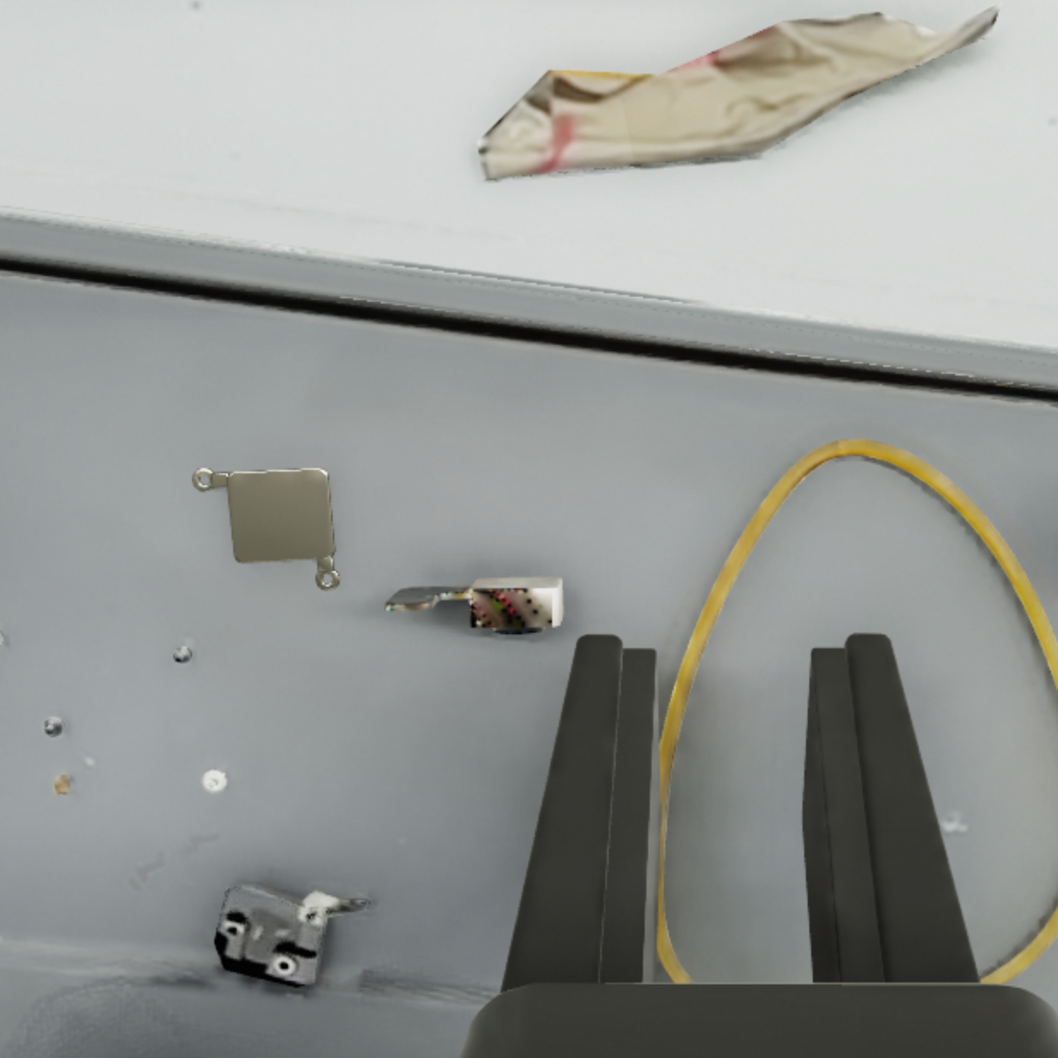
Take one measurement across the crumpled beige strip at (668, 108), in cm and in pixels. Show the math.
Physical size ≈ 5.3 cm
Edge pixels: (478, 149), (961, 47)
Size in pixels = √((961 − 478)² + (149 − 47)²) = 494 px
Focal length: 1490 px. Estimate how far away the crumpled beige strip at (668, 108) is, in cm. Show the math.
Distance from the camera = focal length × physical size / size in pixels = 1490 × 5.3 / 494 = 16.0 cm
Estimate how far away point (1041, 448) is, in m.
0.173
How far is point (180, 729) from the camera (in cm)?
17.4
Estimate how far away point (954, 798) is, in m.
0.180
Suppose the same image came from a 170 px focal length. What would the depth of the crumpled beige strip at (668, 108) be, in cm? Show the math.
Distance from the camera = focal length × physical size / size in pixels = 170 × 5.3 / 494 = 1.8 cm
